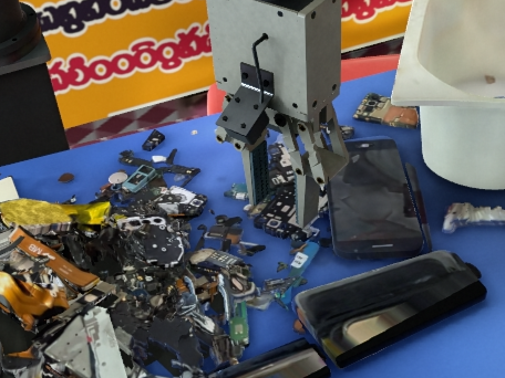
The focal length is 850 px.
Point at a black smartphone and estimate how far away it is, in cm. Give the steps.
Position in the image: (372, 167)
Edges: (327, 205), (410, 194)
Size in the image = √((410 - 327)² + (205 - 194)²) = 84 px
Physical size ≈ 6.8 cm
Depth = focal length · physical size / size in the image = 850 · 6.8 / 84 = 68.8 cm
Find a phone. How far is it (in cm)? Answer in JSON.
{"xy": [378, 312], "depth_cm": 61.4}
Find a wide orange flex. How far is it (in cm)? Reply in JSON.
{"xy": [49, 297], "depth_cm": 60.7}
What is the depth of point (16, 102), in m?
1.123
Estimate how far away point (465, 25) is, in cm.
77.6
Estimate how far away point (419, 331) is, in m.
0.607
